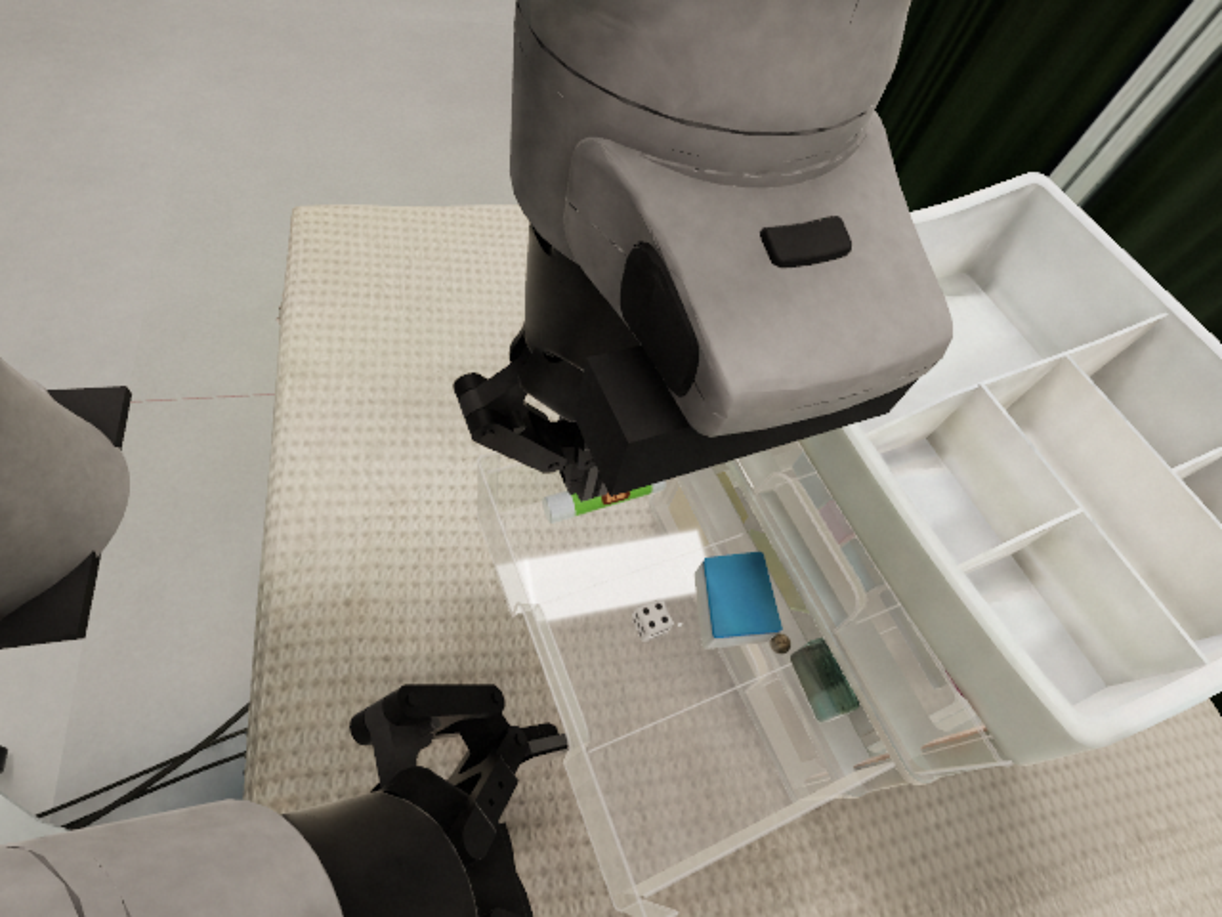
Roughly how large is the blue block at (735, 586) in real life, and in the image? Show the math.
Real span ≈ 4.8 cm
Edge pixels: (732, 554), (743, 645)
Apparent span = √((743 − 732)² + (645 − 554)²) = 92 px
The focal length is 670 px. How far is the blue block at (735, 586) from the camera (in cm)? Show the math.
Distance from the camera = focal length × real span / apparent span = 670 × 4.8 / 92 = 35.0 cm
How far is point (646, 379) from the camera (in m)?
0.157
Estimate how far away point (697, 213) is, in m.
0.138
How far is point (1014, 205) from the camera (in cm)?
32.7
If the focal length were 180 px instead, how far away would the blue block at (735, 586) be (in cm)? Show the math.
Distance from the camera = focal length × real span / apparent span = 180 × 4.8 / 92 = 9.4 cm
